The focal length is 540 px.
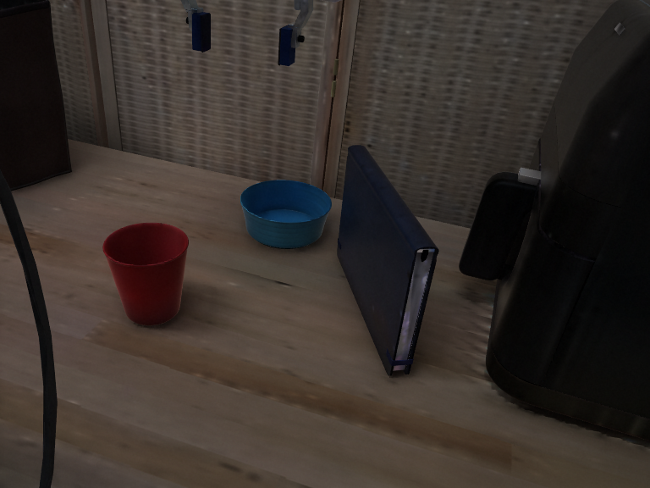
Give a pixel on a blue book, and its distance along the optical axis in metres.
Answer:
[388,295], 0.499 metres

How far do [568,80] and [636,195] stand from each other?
0.711ft

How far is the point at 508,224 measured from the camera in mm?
548

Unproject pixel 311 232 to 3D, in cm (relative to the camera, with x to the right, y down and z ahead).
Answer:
(-1.6, -1.4, 67.5)

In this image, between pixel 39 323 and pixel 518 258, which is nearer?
pixel 39 323

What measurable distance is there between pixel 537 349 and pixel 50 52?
68.6cm

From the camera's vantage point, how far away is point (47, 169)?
77.5 cm

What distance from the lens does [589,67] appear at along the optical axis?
0.459 metres

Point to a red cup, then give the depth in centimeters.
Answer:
(145, 266), 48.5 centimeters

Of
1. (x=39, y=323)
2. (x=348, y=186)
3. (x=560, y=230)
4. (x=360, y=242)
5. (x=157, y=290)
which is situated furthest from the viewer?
(x=348, y=186)

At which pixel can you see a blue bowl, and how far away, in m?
(289, 220), 0.734 m

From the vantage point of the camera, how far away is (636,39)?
376 millimetres

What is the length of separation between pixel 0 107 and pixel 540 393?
2.305 ft

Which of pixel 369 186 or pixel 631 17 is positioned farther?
pixel 369 186

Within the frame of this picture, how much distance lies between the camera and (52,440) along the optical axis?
0.270 m

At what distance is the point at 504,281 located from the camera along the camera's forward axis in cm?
56.9

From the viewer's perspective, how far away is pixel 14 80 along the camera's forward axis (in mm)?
687

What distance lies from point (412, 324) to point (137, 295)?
25.5cm

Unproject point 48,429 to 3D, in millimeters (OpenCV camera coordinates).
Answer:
(-136, 91, 267)

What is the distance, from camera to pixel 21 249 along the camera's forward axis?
233 millimetres
